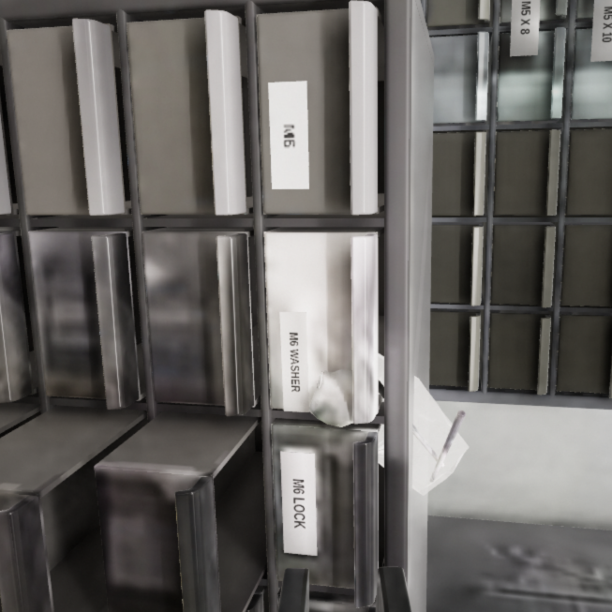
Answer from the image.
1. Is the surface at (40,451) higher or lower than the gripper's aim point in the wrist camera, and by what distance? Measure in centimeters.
up: 3.4
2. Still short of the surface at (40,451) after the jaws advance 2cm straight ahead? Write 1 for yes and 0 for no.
1
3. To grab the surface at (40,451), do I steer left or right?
left
